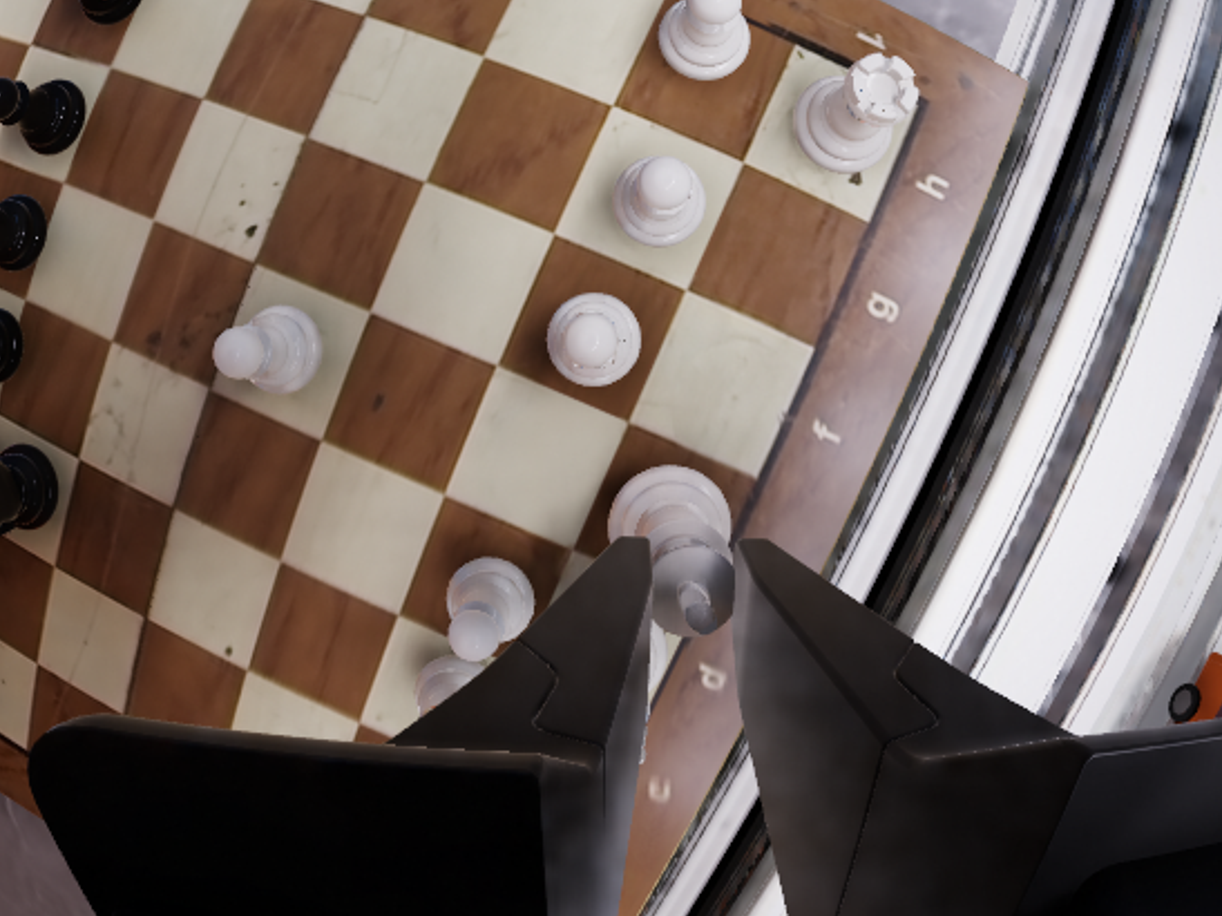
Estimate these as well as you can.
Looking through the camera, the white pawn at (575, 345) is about 5.0 in away.
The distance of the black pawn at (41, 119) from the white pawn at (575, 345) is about 4.7 in.
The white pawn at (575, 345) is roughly 0.6 in across.
